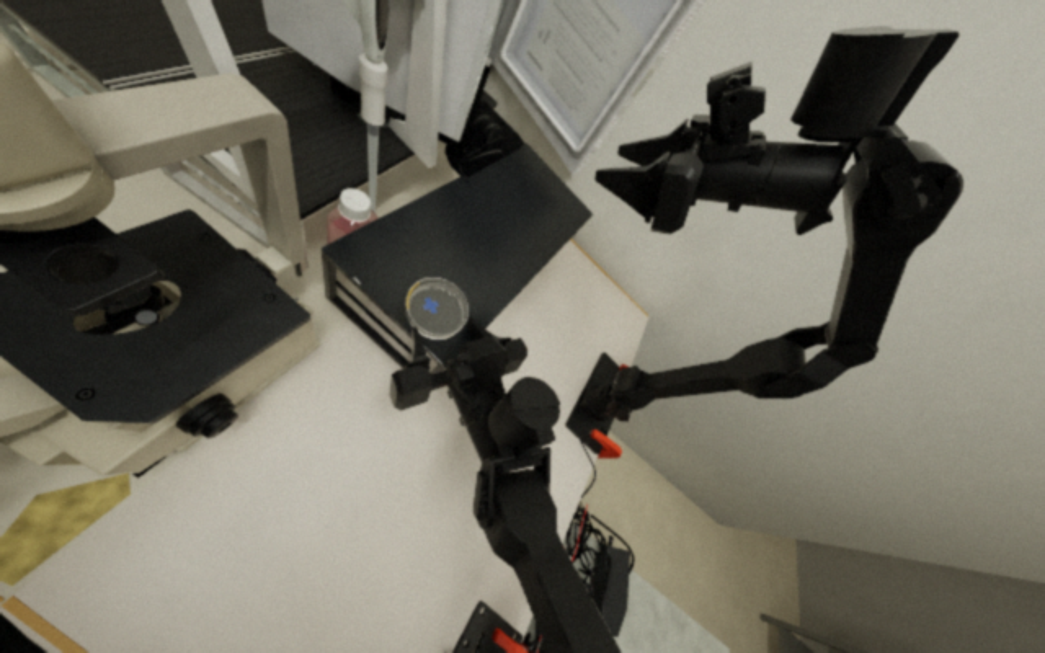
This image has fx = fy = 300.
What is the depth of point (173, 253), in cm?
31.9
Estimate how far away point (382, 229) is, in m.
0.466
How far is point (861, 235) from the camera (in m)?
0.271
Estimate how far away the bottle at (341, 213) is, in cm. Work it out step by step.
Real span ≈ 7.5 cm
Endpoints: (326, 221), (370, 200)
Span in pixels = √((370 - 326)² + (221 - 200)²) = 49 px
Depth = focal length × real span / span in pixels = 300 × 7.5 / 49 = 45.9 cm
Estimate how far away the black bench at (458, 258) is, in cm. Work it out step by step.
Real span ≈ 57.7 cm
Endpoints: (346, 316), (577, 198)
Span in pixels = √((577 - 346)² + (316 - 198)²) = 259 px
Depth = focal length × real span / span in pixels = 300 × 57.7 / 259 = 66.8 cm
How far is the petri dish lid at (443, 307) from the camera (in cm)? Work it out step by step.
Real span ≈ 9.2 cm
Endpoints: (404, 307), (468, 307)
Span in pixels = 468 - 404 = 64 px
Depth = focal length × real span / span in pixels = 300 × 9.2 / 64 = 43.1 cm
